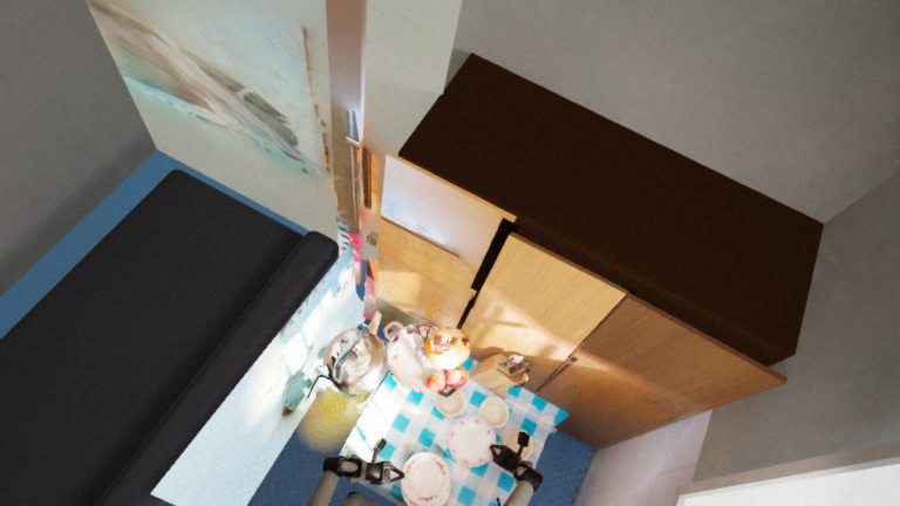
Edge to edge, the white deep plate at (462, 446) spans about 0.18 metres.
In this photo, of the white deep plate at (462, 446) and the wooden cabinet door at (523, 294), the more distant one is the white deep plate.
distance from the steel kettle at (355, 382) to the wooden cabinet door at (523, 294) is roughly 0.78 metres
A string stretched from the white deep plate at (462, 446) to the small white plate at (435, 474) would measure 0.14 metres.
